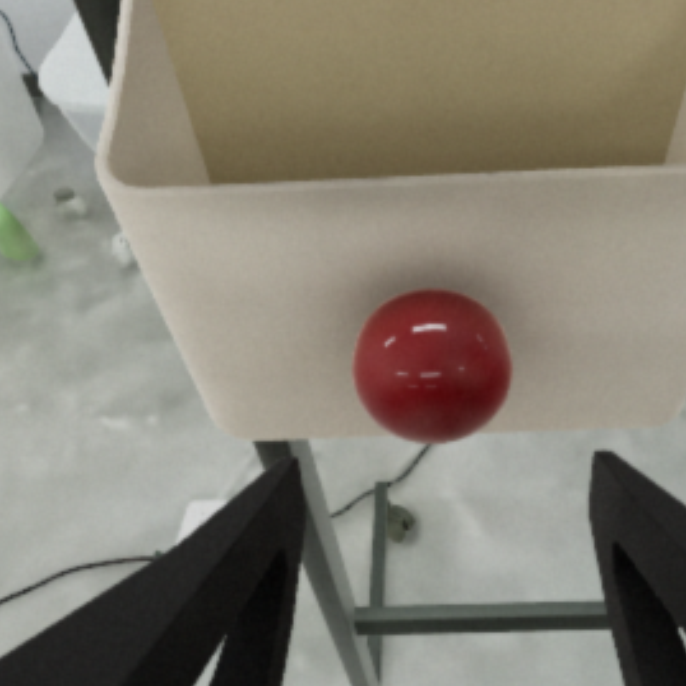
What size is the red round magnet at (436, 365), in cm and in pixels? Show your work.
True span ≈ 2.9 cm
Edges: (352, 365), (511, 365)
Apparent span = 511 - 352 = 159 px
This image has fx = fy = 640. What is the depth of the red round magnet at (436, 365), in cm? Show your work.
Depth = focal length · true span / apparent span = 640 · 2.9 / 159 = 11.7 cm
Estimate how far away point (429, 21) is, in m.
0.136
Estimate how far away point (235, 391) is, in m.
0.146
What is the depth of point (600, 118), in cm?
15.2
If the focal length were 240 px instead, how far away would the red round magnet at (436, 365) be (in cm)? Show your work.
Depth = focal length · true span / apparent span = 240 · 2.9 / 159 = 4.4 cm
